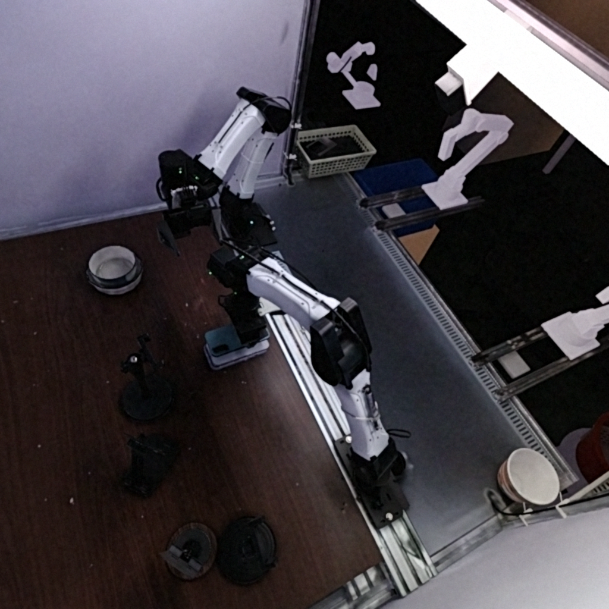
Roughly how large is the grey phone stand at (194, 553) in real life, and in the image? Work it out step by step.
Physical span ≈ 9.5 cm
Opposite edges: (173, 532), (209, 568)
Span in pixels = √((209 - 173)² + (568 - 532)²) = 51 px
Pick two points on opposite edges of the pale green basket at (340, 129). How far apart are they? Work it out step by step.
Physical span ≈ 17.7 cm
Opposite edges: (331, 127), (338, 172)
Span in pixels = √((338 - 331)² + (172 - 127)²) = 46 px
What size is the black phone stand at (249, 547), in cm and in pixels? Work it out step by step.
Physical span ≈ 11.3 cm
Opposite edges: (219, 563), (274, 535)
Span in pixels = √((274 - 219)² + (563 - 535)²) = 62 px
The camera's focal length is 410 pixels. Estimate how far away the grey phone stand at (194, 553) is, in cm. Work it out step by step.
Distance from the camera = focal length · physical span / span in pixels = 410 · 9.5 / 51 = 76.4 cm
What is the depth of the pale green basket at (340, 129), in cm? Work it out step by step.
Distance from the camera = focal length · physical span / span in pixels = 410 · 17.7 / 46 = 157.8 cm
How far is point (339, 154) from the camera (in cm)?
148.2
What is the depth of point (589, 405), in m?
2.04
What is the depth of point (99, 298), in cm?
107.9
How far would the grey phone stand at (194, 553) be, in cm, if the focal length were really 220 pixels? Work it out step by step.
Distance from the camera = focal length · physical span / span in pixels = 220 · 9.5 / 51 = 41.0 cm
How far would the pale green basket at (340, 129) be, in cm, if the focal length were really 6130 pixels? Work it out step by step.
Distance from the camera = focal length · physical span / span in pixels = 6130 · 17.7 / 46 = 2358.7 cm
